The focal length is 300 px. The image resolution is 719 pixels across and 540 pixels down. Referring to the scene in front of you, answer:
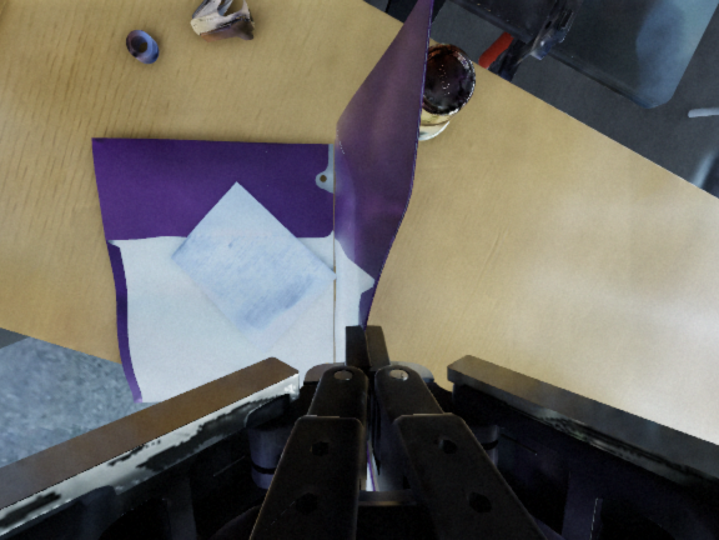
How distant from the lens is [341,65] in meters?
0.317

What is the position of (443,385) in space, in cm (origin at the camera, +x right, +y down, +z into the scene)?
(10.7, 14.9, 39.5)

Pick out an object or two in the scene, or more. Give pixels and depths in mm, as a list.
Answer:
- staple remover (211,21): 279 mm
- paper slip (234,238): 320 mm
- purple folder (146,224): 308 mm

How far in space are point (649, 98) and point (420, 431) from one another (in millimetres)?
506

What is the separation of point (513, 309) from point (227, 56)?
1.410ft

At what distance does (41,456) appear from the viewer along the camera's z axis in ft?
0.143

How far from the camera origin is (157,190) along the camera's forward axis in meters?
0.303

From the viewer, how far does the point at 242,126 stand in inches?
12.35

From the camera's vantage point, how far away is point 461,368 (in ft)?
0.236

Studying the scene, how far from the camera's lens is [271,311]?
1.108 ft

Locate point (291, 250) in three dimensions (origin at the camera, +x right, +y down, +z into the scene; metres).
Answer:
(-0.076, -0.021, 0.331)

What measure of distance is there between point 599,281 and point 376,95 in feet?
1.316

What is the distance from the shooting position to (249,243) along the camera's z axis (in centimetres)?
32.3

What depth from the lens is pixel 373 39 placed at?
1.041ft

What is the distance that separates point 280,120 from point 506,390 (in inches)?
13.12

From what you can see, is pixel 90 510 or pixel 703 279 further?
pixel 703 279

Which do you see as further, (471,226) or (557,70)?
(557,70)
